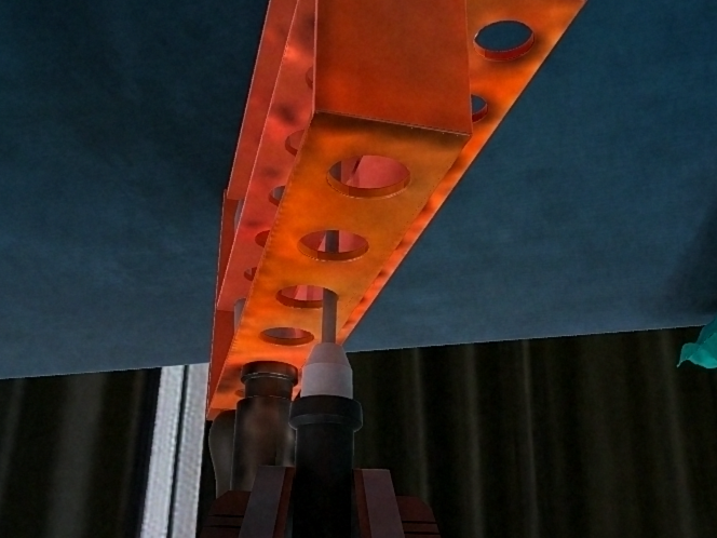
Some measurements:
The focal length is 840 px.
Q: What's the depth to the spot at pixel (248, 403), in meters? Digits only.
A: 0.210
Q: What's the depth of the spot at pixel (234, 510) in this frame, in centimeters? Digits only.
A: 14.2
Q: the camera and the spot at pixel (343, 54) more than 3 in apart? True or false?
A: true
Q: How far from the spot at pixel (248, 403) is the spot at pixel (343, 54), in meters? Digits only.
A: 0.113
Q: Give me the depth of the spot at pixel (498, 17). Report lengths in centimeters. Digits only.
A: 14.1
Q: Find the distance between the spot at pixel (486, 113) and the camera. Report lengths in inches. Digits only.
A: 6.5
